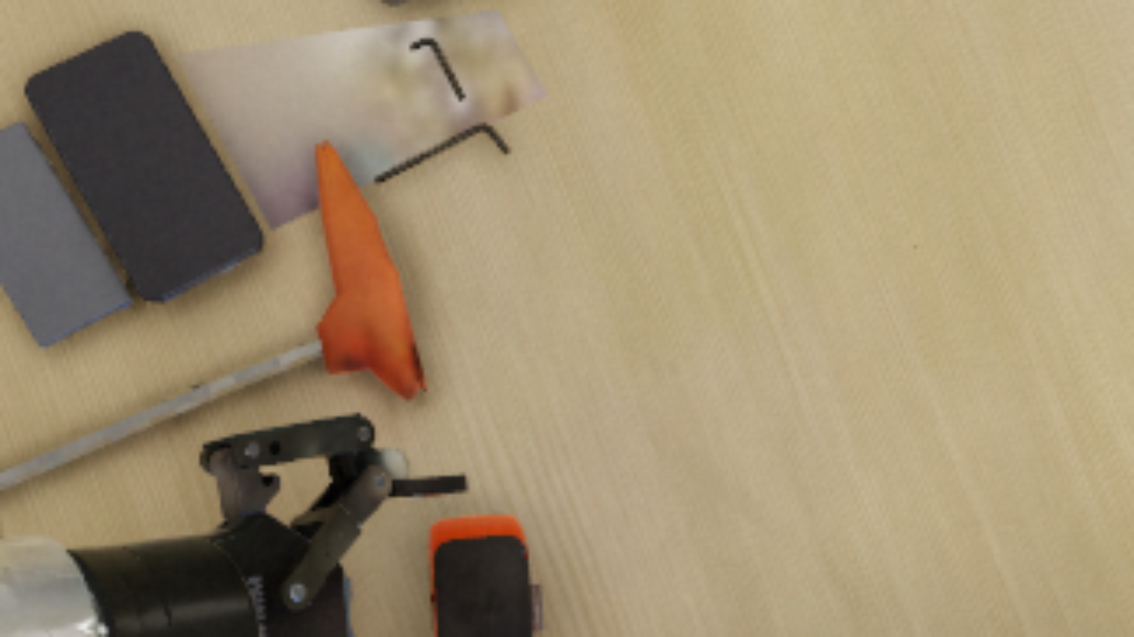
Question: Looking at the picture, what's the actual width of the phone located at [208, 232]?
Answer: approximately 5.9 cm

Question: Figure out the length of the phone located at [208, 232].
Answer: approximately 11.9 cm

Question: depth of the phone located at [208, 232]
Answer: approximately 69.8 cm

